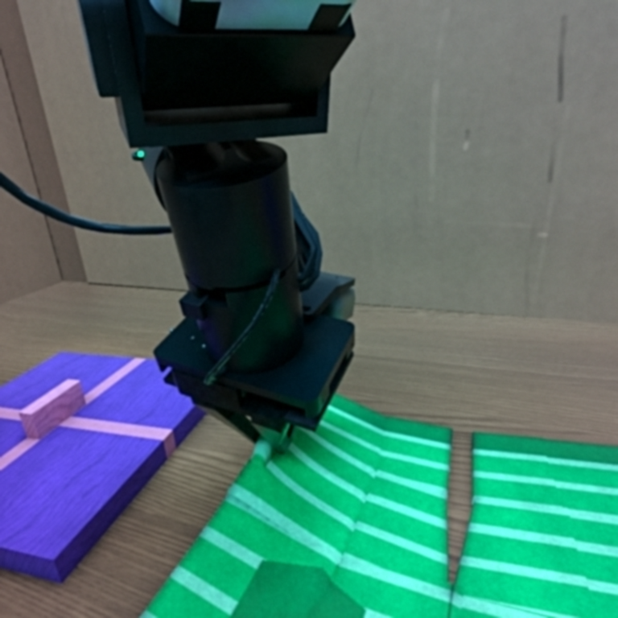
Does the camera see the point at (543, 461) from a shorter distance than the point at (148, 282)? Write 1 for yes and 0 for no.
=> 1
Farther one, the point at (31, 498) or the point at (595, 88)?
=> the point at (595, 88)
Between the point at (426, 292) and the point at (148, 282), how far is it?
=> 50.7cm
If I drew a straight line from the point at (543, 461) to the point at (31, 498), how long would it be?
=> 37.4cm
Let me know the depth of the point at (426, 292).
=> 65.2cm
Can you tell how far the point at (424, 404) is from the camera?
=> 43.4cm
